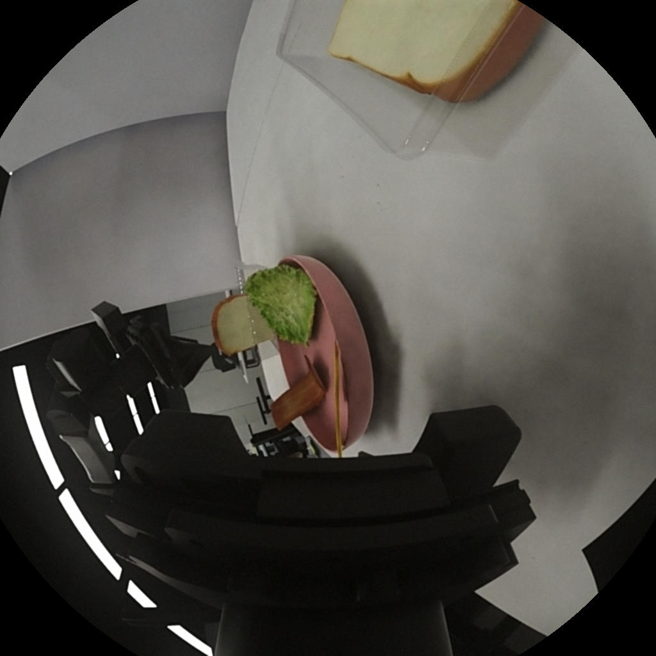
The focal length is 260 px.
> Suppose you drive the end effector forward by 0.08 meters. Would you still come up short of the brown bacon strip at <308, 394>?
Yes
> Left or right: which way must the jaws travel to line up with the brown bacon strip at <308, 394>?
Easy: left.
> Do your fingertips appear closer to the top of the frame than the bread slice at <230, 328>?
No.
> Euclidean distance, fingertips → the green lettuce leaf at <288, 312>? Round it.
I estimate 21 centimeters.
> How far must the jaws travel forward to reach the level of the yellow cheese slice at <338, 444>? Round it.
3 centimeters in the pointing direction.
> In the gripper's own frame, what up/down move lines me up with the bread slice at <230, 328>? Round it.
The gripper's vertical error to the bread slice at <230, 328>, expressed in its own frame, is 3 centimeters down.
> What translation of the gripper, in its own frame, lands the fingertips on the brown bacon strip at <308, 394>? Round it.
Go 3 centimeters to the left, 7 centimeters down and 17 centimeters forward.
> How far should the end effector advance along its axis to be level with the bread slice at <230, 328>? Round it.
The bread slice at <230, 328> is 29 centimeters ahead.
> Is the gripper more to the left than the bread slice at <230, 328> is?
No
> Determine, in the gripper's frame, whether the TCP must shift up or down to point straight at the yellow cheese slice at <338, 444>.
Shift down.
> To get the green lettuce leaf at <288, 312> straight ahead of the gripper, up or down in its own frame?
Go up.
